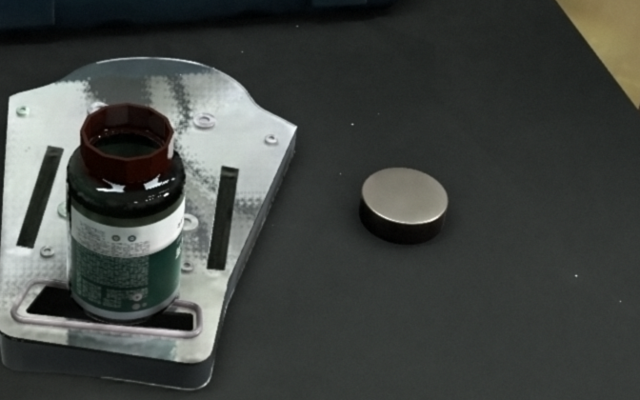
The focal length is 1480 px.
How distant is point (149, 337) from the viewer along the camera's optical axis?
0.81 m

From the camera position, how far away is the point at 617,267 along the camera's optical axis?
92.8cm

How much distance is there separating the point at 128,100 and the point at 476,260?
251 mm

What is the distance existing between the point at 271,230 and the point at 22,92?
0.19 m

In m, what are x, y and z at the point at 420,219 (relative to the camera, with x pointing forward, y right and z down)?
(0.915, 0.062, 0.012)

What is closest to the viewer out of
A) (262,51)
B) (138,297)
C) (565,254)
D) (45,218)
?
(138,297)

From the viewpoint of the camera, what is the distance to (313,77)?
1.05 m

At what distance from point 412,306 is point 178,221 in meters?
0.17

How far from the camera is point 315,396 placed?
820 millimetres

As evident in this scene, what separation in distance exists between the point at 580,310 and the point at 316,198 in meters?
0.18

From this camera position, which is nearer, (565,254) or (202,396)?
(202,396)

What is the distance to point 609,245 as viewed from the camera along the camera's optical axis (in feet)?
3.09

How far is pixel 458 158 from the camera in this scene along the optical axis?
99.5 cm

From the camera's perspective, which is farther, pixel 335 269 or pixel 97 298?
pixel 335 269

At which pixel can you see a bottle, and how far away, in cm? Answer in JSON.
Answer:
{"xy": [102, 267], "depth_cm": 78.4}

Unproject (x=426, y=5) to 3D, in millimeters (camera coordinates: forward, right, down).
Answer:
(1135, 81, -149)

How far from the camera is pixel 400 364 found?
84.5 cm

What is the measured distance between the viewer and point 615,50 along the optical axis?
2450 mm
